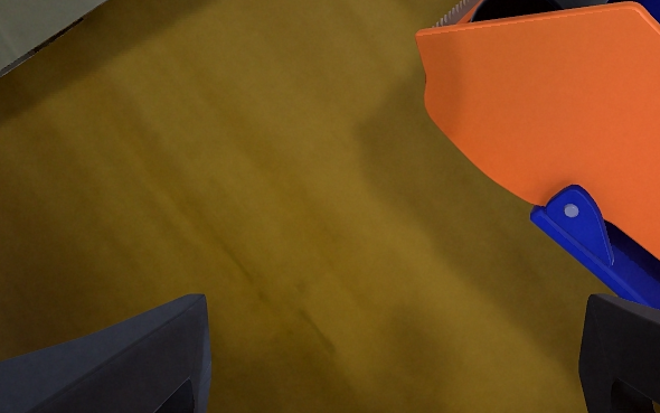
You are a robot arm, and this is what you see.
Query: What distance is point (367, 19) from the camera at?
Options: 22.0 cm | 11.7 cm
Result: 22.0 cm
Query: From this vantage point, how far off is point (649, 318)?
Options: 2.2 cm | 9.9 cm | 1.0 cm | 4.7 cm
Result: 9.9 cm
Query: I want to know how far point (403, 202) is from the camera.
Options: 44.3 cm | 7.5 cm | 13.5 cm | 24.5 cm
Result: 24.5 cm
